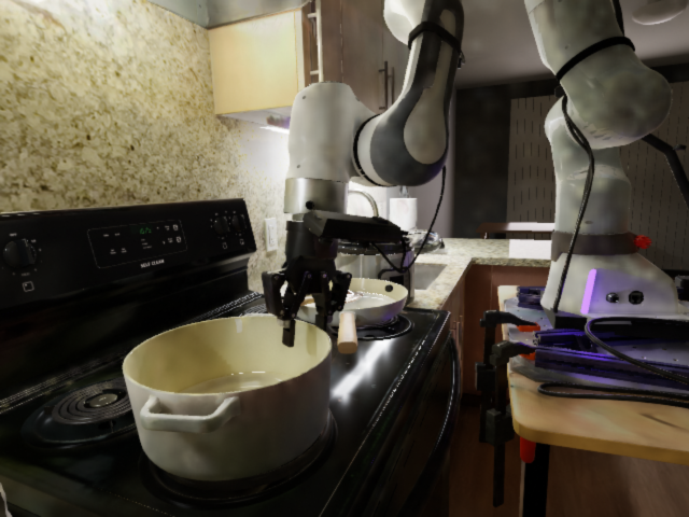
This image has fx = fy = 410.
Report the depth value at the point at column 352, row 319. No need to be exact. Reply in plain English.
Somewhere near 0.80 meters.
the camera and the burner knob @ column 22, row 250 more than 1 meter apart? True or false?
False
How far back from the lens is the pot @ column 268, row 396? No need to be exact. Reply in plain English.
Maybe 0.41 meters.
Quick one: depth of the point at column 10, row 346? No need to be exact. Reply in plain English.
Depth: 0.65 meters.
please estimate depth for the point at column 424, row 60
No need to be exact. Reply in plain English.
0.49 meters from the camera.
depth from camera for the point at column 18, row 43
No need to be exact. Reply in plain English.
Depth: 0.72 meters.
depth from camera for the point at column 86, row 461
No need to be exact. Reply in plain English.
0.49 meters, roughly.
